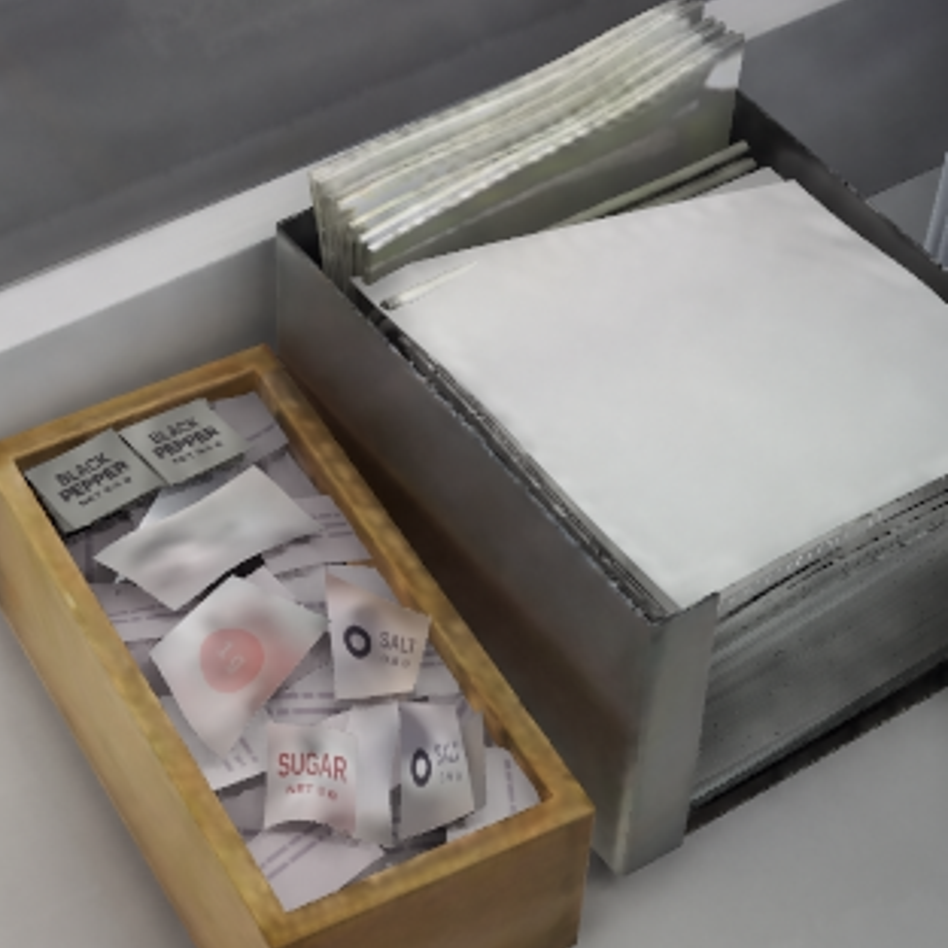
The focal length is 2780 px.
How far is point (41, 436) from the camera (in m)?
0.764
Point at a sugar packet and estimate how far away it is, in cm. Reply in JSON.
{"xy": [296, 764], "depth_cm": 68.6}
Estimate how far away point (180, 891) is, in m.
0.721
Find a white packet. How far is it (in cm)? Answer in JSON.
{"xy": [244, 502], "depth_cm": 74.5}
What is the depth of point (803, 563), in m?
0.682
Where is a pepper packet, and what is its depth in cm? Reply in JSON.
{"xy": [205, 439], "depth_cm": 76.1}
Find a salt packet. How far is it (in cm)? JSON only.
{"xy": [387, 645], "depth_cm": 71.2}
